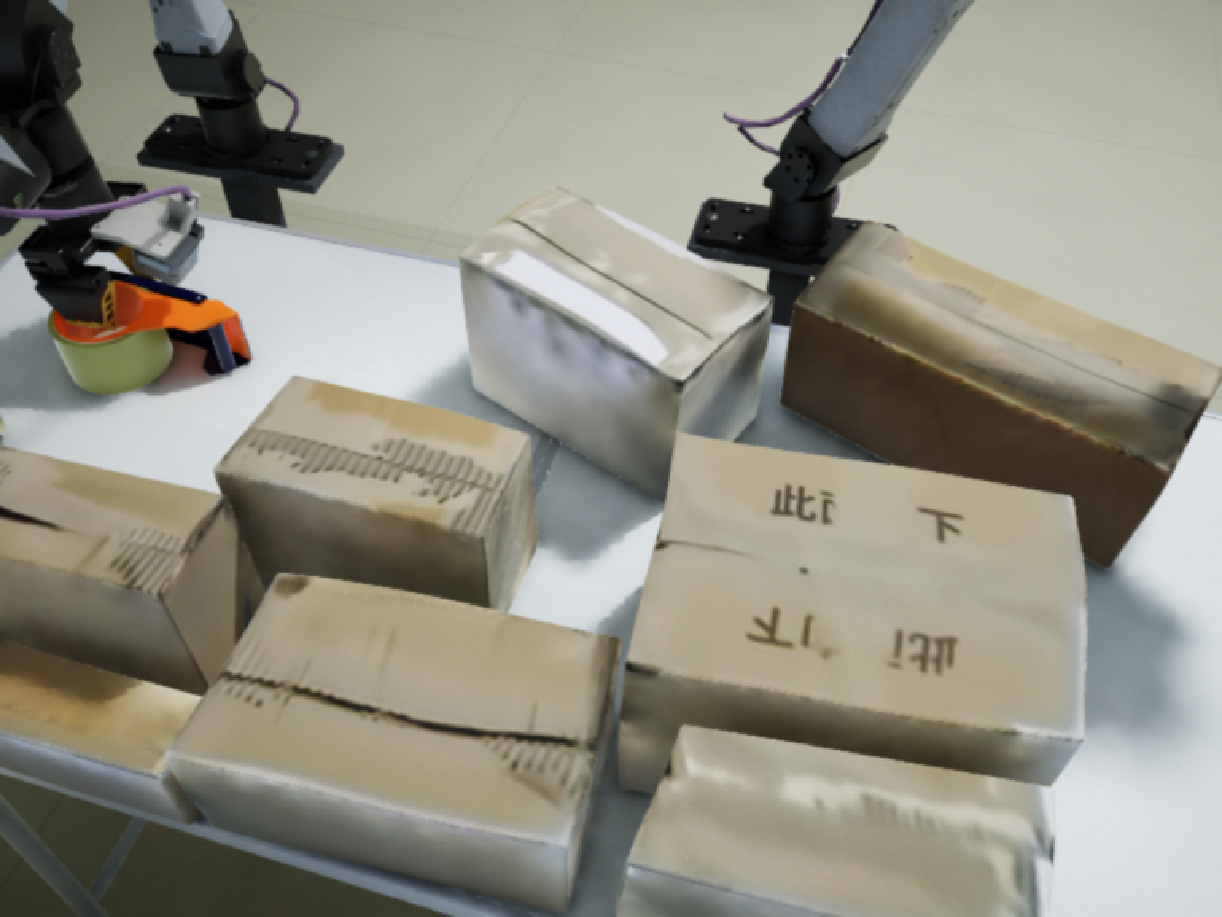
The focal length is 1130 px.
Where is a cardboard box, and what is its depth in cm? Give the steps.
Position in the image: (659, 325)
Edge pixels: (467, 248), (751, 420)
Apparent size = √((751 − 467)² + (420 − 248)²) = 332 px
Actual size ≈ 27.5 cm
Distance from the camera = focal length × actual size ÷ apparent size = 1130 × 27.5 ÷ 332 = 93.6 cm
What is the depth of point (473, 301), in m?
0.922
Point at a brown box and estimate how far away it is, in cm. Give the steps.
Position in the image: (339, 693)
Edge pixels: (211, 684), (601, 777)
Apparent size = √((601 − 211)² + (777 − 684)²) = 401 px
Actual size ≈ 24.4 cm
Distance from the camera = focal length × actual size ÷ apparent size = 1130 × 24.4 ÷ 401 = 68.8 cm
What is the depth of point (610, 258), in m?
0.903
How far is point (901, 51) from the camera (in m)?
0.911
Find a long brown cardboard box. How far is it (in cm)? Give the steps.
Position in the image: (952, 347)
Edge pixels: (802, 291), (1173, 472)
Apparent size = √((1173 − 802)² + (472 − 291)²) = 413 px
Actual size ≈ 30.2 cm
Distance from the camera = focal length × actual size ÷ apparent size = 1130 × 30.2 ÷ 413 = 82.6 cm
